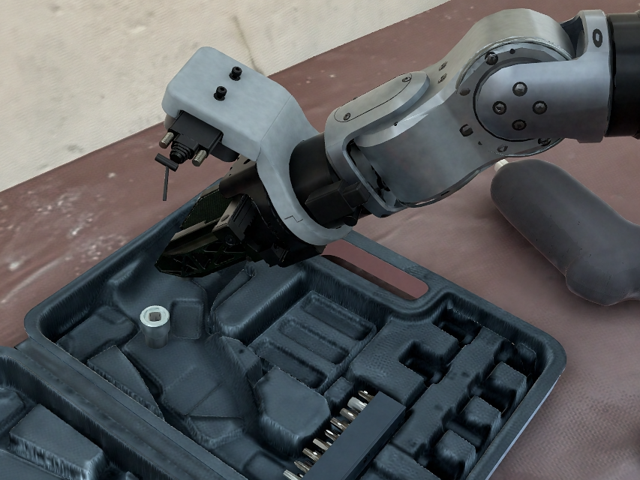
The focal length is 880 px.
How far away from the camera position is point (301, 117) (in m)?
0.469

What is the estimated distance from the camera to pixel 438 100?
0.394 meters

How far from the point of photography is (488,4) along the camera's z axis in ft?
2.803

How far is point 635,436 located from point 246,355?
0.717 feet

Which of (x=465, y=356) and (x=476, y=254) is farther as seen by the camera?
(x=476, y=254)

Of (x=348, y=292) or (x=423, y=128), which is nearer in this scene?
(x=423, y=128)

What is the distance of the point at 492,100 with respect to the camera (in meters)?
0.384

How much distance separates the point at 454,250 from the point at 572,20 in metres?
0.213

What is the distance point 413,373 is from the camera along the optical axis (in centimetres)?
48.1

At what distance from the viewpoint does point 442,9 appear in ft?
2.769

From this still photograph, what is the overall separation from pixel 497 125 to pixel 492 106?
0.010 m

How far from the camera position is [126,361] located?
0.476 metres

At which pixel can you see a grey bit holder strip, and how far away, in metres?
(342,460), 0.435 metres

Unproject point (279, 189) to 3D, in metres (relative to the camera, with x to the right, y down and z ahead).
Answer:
(-0.020, -0.025, 0.444)

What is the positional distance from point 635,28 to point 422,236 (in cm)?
24.6

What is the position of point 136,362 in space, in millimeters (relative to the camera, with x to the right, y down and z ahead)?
(-103, 69, 496)

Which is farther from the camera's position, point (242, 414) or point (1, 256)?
point (1, 256)

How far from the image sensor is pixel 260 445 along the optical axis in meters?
0.460
